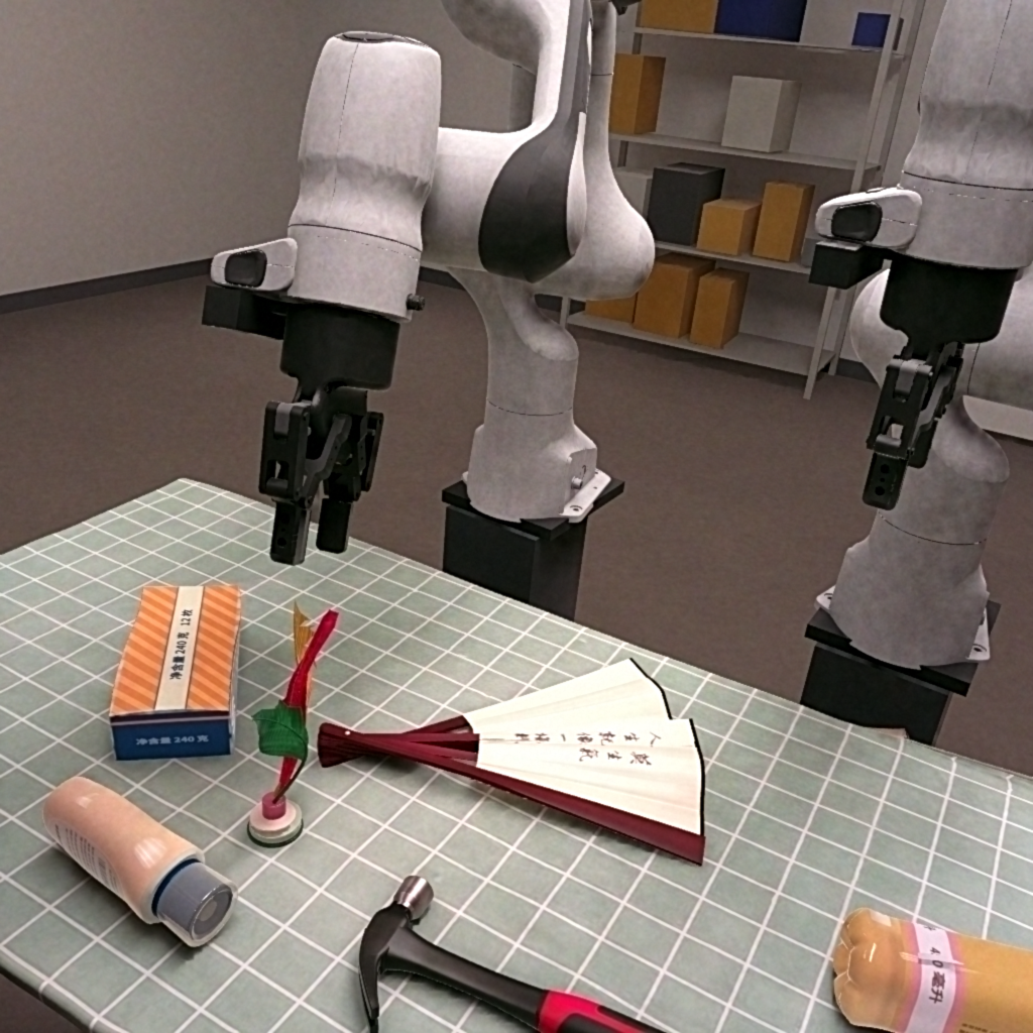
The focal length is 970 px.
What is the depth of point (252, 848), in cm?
72.6
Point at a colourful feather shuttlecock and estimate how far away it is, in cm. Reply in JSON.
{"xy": [287, 826], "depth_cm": 72.8}
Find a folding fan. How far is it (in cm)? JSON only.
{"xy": [611, 764], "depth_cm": 81.6}
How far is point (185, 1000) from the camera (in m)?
0.61
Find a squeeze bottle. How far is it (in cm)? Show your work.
Position in the image: (87, 818)
Endpoints: (92, 875), (141, 810)
Size in pixels = sqrt((141 - 92)**2 + (875 - 810)**2) = 81 px
Physical size ~ 5.7 cm
Depth = focal length * physical size / size in pixels = 970 * 5.7 / 81 = 68.3 cm
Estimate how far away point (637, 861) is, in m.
0.75
